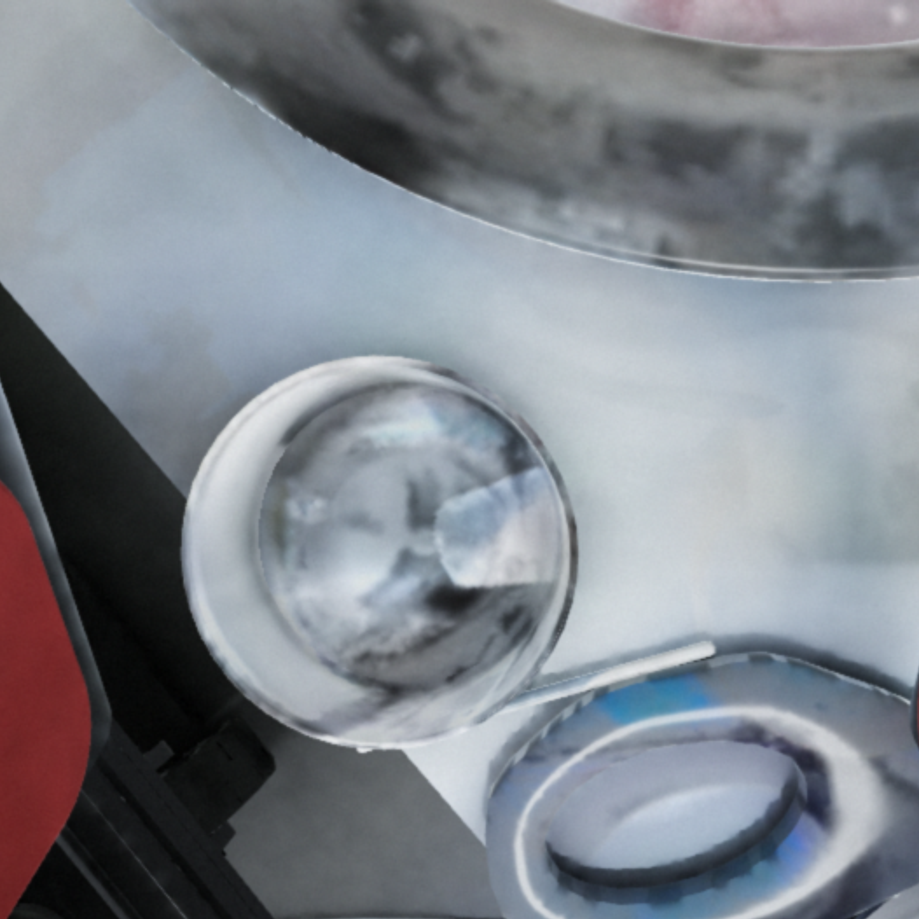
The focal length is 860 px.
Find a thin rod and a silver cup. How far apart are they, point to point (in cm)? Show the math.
Thin rod: pixel (692, 654), depth ≈ 10.9 cm
Silver cup: pixel (400, 532), depth ≈ 10.8 cm
Gap across the image ≈ 4.0 cm
Depth gap = 10.9 − 10.8 = 0.1 cm
Distance = √(gap across the image² + depth gap²) = √(4.0² + 0.1²) = 4.0 cm
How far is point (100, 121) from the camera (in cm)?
10.7
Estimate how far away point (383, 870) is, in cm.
65.4
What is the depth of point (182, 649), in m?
0.640
